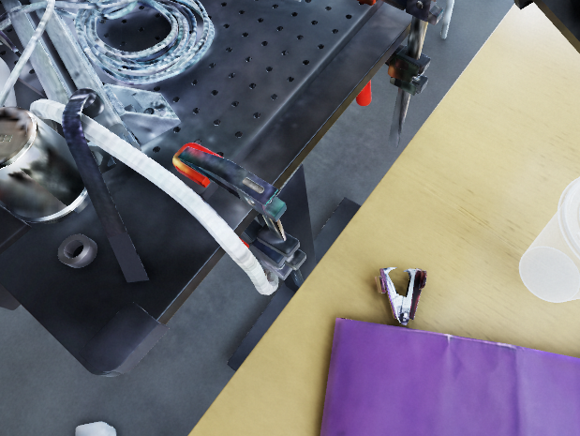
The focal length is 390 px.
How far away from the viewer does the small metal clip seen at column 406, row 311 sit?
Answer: roughly 36.7 cm
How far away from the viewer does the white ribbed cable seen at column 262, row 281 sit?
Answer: roughly 36.8 cm
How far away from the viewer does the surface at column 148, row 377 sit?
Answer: roughly 109.7 cm
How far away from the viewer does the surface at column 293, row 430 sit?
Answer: roughly 35.0 cm
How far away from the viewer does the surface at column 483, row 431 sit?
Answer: roughly 31.3 cm
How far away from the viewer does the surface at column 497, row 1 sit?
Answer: roughly 159.8 cm
